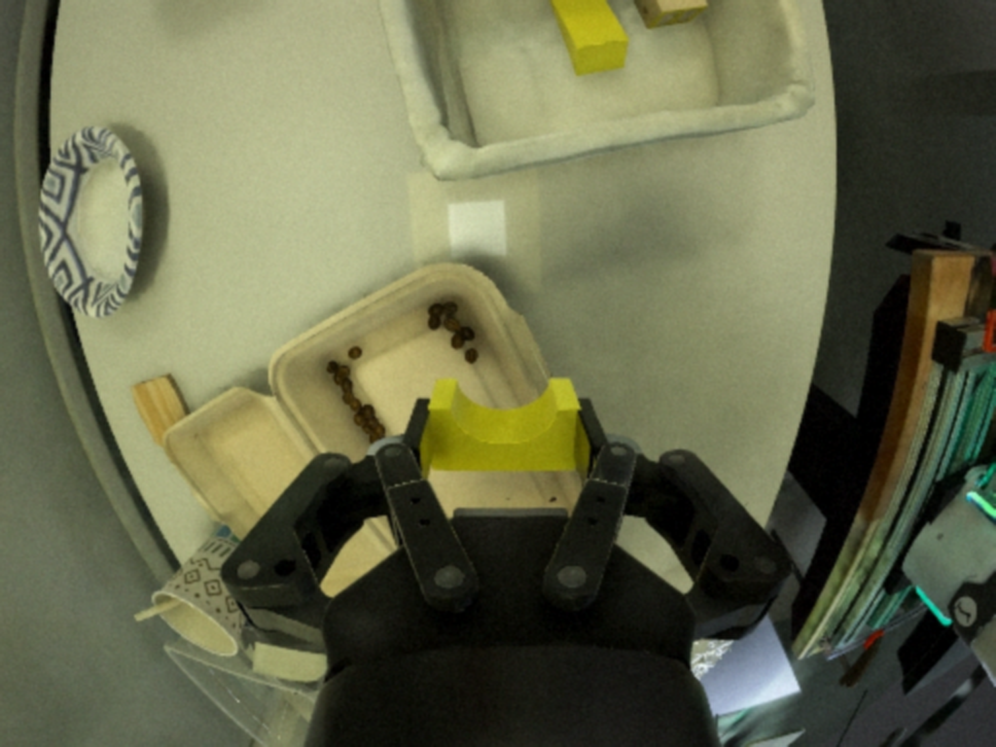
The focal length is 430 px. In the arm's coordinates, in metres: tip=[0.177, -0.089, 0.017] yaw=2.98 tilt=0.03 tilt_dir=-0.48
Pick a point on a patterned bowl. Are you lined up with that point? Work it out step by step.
Patterned bowl: pixel (96, 267)
Going straight down, the gripper lands at: (505, 353)
Offset right in the image ≈ -0.350 m
Offset up in the image ≈ 0.073 m
Image right, in the arm's axes = (cos(yaw), sin(yaw)) = (cos(2.98), sin(2.98)) = (-0.987, 0.161)
Image up, in the arm's axes = (-sin(yaw), cos(yaw)) = (-0.161, -0.987)
Move = offset right * image right + offset up * image up = -0.350 * (-0.987, 0.161) + 0.073 * (-0.161, -0.987) = (0.334, -0.128) m
Target = tip + move = (0.177, -0.089) + (0.334, -0.128) = (0.511, -0.217) m
Distance to move = sqrt(0.334^2 + (-0.128)^2) = 0.358 m
Lined up (within 0.02 m)? 0.358 >= 0.02, so no
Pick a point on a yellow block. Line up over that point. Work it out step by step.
Yellow block: pixel (604, 49)
Going straight down, the gripper lands at: (505, 353)
Offset right in the image ≈ 0.052 m
Offset up in the image ≈ 0.174 m
Image right, in the arm's axes = (cos(yaw), sin(yaw)) = (cos(2.98), sin(2.98)) = (-0.987, 0.161)
Image up, in the arm's axes = (-sin(yaw), cos(yaw)) = (-0.161, -0.987)
Move = offset right * image right + offset up * image up = 0.052 * (-0.987, 0.161) + 0.174 * (-0.161, -0.987) = (-0.079, -0.163) m
Target = tip + move = (0.177, -0.089) + (-0.079, -0.163) = (0.098, -0.252) m
Distance to move = sqrt((-0.079)^2 + (-0.163)^2) = 0.181 m
Lined up before the move (within 0.02 m)? 0.181 >= 0.02, so no
